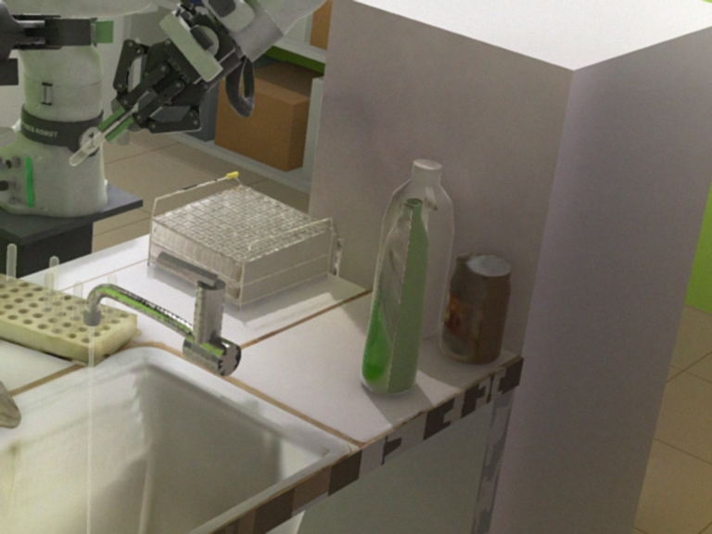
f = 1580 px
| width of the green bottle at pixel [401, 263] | 0.06 m |
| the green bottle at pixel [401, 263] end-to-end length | 0.22 m |
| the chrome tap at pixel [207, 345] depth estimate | 1.53 m |
